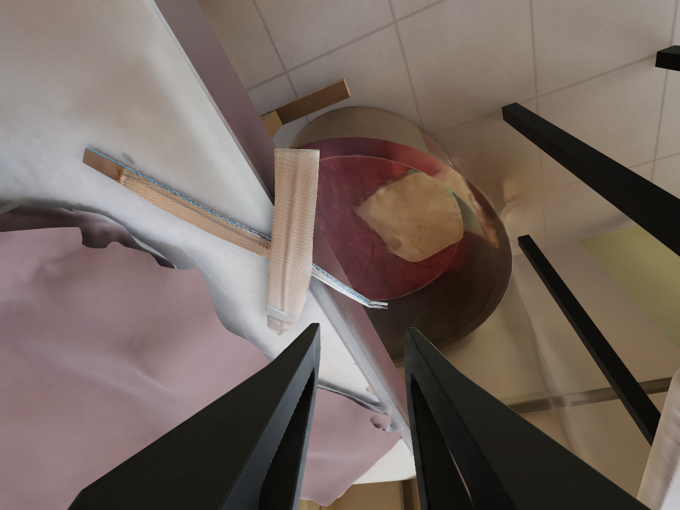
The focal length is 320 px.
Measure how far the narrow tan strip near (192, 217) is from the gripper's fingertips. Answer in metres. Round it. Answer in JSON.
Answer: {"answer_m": 0.10}
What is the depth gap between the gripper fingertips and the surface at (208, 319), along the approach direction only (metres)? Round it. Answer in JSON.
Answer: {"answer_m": 0.04}
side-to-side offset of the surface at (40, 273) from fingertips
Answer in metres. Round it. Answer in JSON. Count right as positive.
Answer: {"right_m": -0.15}
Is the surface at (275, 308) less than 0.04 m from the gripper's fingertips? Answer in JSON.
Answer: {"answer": false}
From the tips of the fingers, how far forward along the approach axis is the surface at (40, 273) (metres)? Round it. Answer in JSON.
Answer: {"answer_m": 0.03}
